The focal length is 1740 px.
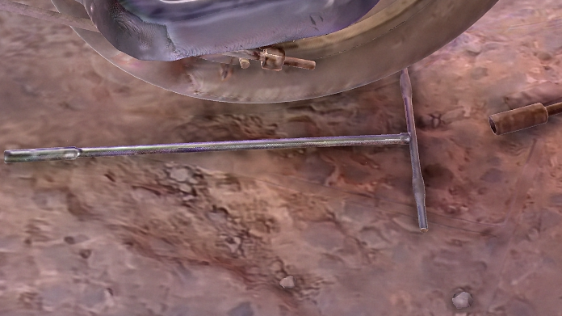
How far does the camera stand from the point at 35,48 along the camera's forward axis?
1.335m

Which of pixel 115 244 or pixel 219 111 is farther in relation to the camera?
pixel 219 111

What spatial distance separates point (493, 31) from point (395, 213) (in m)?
0.210

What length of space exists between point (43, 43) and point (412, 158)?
1.014ft

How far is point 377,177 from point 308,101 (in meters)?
0.091

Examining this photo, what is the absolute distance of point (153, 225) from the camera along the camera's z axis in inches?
47.31

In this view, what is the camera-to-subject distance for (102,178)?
123.3 cm

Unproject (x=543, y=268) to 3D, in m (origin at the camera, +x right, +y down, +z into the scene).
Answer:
(0.175, 0.074, 1.163)

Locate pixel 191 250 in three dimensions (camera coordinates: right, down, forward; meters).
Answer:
(-0.061, 0.063, 1.184)

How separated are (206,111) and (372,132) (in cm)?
12.4

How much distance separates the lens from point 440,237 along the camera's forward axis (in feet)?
3.895

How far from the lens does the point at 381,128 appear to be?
49.74 inches

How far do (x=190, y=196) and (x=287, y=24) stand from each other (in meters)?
0.270

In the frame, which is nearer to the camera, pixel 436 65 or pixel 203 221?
pixel 203 221

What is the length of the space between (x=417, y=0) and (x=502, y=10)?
0.503ft

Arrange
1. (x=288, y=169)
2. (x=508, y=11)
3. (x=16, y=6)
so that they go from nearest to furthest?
(x=16, y=6)
(x=288, y=169)
(x=508, y=11)

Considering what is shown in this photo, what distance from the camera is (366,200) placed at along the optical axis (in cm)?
121.3

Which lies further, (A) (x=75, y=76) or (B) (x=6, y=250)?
(A) (x=75, y=76)

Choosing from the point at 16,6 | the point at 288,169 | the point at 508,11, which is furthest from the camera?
the point at 508,11

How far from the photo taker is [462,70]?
130.2 cm

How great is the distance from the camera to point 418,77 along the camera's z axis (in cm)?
130.2

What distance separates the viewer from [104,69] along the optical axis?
1317 millimetres

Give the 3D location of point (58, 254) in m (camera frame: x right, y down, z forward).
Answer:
(-0.150, 0.065, 1.179)
